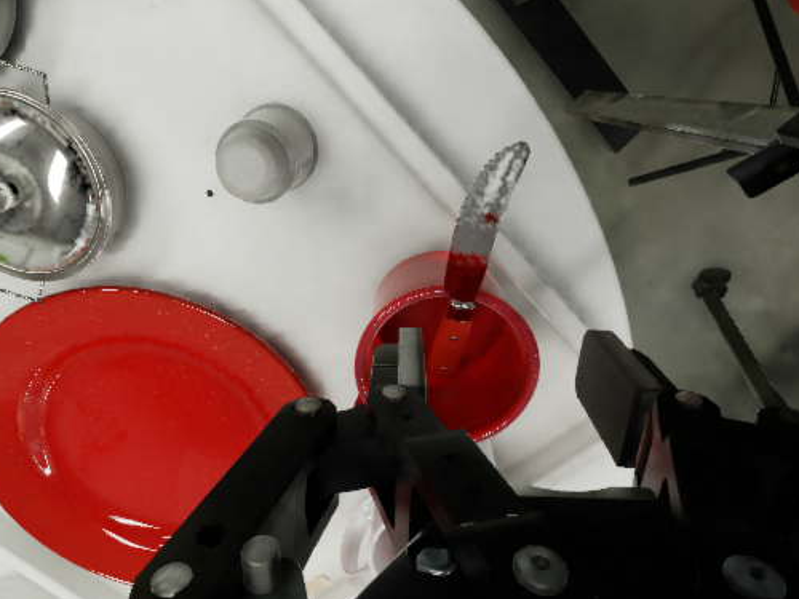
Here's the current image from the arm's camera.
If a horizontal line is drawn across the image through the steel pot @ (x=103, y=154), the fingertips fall below it.
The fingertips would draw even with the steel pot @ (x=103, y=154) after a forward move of 16 centimeters.
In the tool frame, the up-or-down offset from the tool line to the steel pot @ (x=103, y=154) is 4 centimeters up.
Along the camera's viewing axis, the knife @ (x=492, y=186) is 18 centimeters out.
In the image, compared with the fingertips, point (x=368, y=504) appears lower.
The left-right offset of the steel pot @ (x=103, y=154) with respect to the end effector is 19 centimeters left.
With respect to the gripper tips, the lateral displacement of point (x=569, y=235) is 7 centimeters right.
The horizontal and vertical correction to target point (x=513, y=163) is 0 centimeters right and 5 centimeters up.
